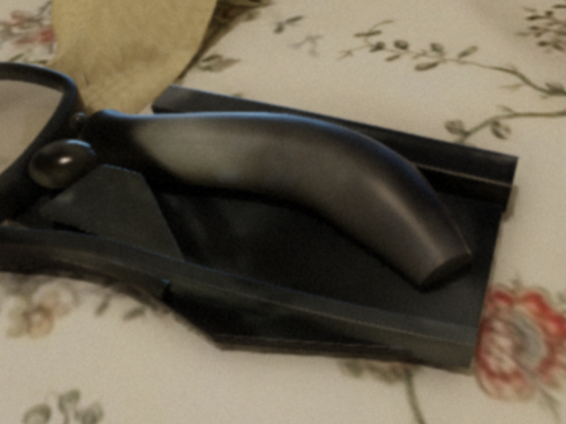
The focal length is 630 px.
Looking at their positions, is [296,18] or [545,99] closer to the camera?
[545,99]

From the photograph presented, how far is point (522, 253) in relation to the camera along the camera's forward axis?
0.14m

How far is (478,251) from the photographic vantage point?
12.9 cm

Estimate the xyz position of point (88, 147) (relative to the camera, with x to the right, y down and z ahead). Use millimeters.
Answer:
(-46, -15, 152)

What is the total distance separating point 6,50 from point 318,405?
16.9 cm

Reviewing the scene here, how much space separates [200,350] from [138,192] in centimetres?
3.7

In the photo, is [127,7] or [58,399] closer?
[58,399]

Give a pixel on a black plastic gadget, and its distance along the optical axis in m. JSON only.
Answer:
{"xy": [176, 187], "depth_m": 0.154}

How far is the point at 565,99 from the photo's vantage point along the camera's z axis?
164 millimetres

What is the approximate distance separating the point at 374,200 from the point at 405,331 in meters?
0.03

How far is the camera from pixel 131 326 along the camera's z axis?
135 millimetres

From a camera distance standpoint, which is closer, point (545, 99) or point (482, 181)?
point (482, 181)

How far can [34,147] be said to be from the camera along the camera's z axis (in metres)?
0.15

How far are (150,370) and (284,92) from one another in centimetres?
8.7

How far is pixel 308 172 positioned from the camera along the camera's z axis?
0.13 metres

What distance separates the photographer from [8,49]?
0.22 metres

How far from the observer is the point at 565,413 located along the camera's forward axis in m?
0.11

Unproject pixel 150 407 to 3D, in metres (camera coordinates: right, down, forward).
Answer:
(-0.025, 0.037, 0.123)
